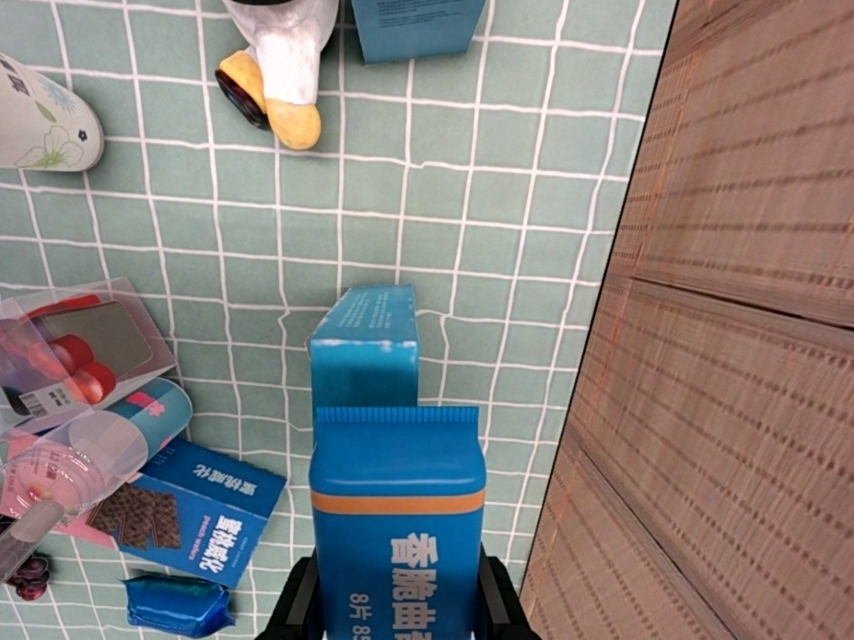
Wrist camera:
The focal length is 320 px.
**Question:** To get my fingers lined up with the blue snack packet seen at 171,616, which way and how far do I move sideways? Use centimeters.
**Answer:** left 24.4

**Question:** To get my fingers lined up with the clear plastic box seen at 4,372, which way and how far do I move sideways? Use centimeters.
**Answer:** left 25.0

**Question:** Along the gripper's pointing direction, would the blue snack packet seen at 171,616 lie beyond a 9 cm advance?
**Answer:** Yep.

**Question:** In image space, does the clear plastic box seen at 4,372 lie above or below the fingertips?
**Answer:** Above.

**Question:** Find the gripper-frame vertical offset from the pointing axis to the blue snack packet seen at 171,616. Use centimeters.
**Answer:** down 22.0

